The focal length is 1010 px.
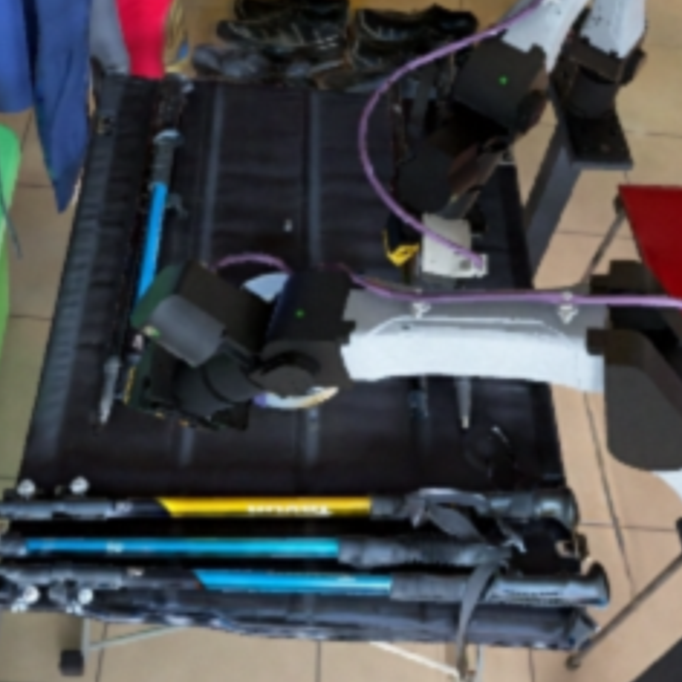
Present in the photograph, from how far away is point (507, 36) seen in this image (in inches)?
37.72

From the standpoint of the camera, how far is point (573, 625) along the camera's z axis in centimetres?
95.8

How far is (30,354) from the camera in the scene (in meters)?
1.647

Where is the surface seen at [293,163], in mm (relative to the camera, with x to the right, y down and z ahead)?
(-62, -227, 1276)

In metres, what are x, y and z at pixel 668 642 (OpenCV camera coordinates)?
(0.466, 0.429, 1.513)

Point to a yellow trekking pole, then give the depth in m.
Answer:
(391, 510), 0.987 m

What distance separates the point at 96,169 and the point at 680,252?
0.755 m

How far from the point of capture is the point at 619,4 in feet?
3.746

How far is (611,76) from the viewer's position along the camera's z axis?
49.84 inches

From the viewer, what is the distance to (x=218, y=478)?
39.81 inches

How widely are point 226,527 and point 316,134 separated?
1.846 ft

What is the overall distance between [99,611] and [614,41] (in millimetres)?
856

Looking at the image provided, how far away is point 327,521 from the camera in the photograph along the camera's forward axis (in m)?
1.000

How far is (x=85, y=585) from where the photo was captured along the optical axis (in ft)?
2.995

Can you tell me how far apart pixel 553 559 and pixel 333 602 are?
22.1 centimetres
